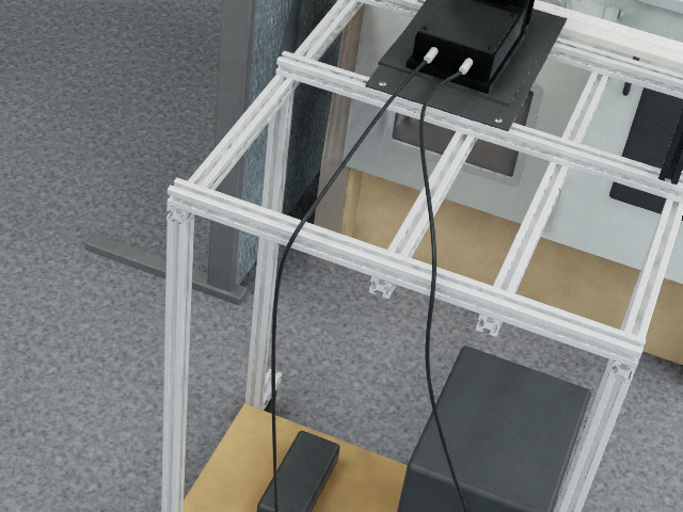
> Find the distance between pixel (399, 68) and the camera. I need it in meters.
1.37 m
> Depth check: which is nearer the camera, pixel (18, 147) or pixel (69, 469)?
pixel (69, 469)
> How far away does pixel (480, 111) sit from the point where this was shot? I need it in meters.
1.33 m
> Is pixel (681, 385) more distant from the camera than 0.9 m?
yes
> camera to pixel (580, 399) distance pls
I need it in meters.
1.44 m
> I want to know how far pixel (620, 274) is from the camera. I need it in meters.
1.94 m
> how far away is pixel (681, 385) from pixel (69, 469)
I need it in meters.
0.94 m
